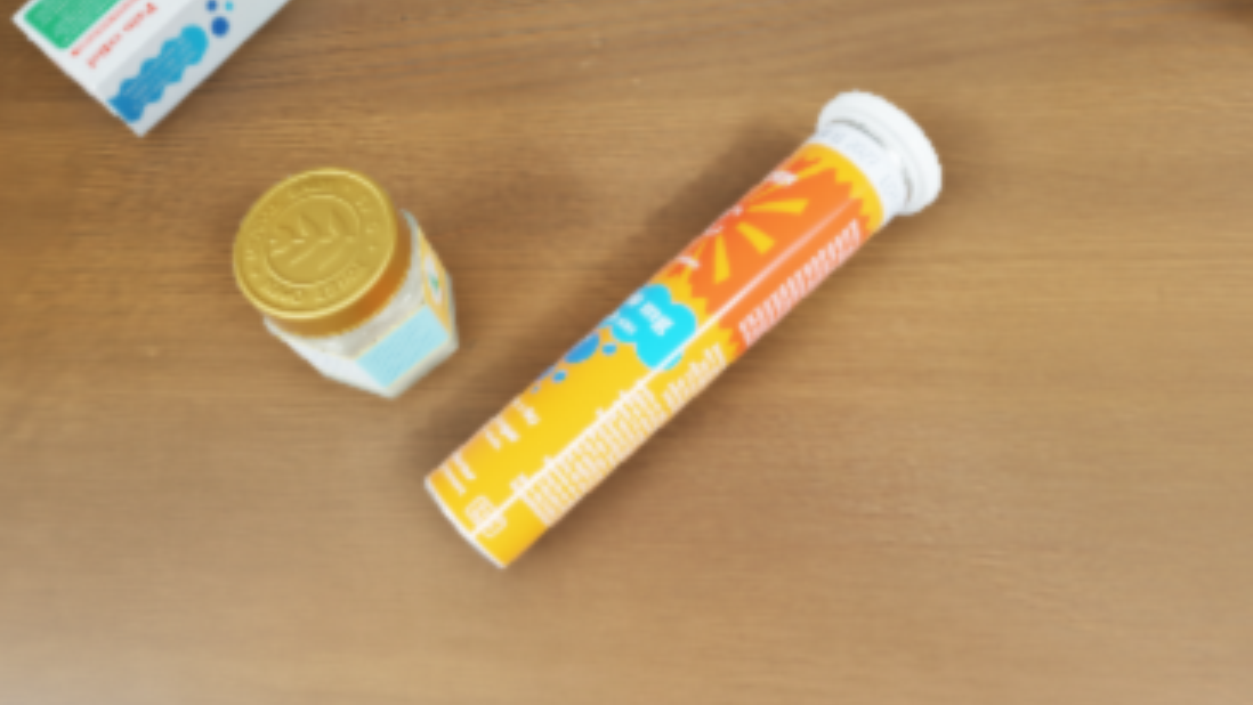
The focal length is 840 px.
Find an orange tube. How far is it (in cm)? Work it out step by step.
Pixel: (587, 388)
Opposite edges: (456, 530), (890, 145)
Span in pixels = sqrt((890 - 456)**2 + (530 - 145)**2) = 580 px
True span ~ 13.1 cm
Depth = focal length * true span / span in pixels = 840 * 13.1 / 580 = 19.0 cm
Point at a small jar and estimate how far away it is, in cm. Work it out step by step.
Pixel: (398, 347)
Opposite edges: (318, 368), (444, 268)
Span in pixels = sqrt((444 - 318)**2 + (368 - 268)**2) = 161 px
True span ~ 4.2 cm
Depth = focal length * true span / span in pixels = 840 * 4.2 / 161 = 21.9 cm
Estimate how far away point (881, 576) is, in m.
0.189
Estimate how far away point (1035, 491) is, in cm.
19.0
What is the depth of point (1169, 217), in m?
0.207
